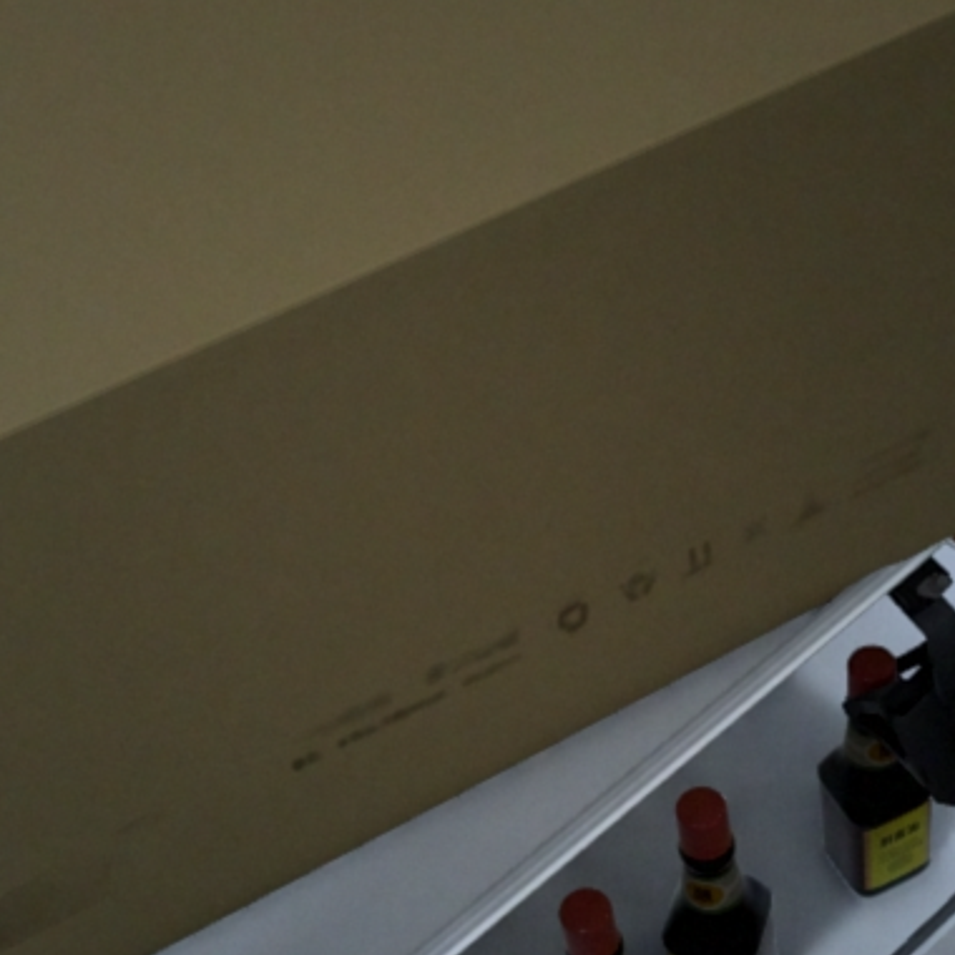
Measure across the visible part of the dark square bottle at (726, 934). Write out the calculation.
Real size ≈ 7.2 cm
Opposite edges: (661, 940), (773, 930)
Size in the image = √((773 − 661)² + (940 − 930)²) = 112 px
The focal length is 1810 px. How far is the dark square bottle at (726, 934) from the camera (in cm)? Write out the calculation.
Distance from the camera = focal length × real size ÷ size in the image = 1810 × 7.2 ÷ 112 = 116.4 cm
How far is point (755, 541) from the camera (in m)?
0.796
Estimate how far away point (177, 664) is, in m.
0.671
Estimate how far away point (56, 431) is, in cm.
57.8
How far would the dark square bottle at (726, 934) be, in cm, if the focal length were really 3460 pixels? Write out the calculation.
Distance from the camera = focal length × real size ÷ size in the image = 3460 × 7.2 ÷ 112 = 222.4 cm
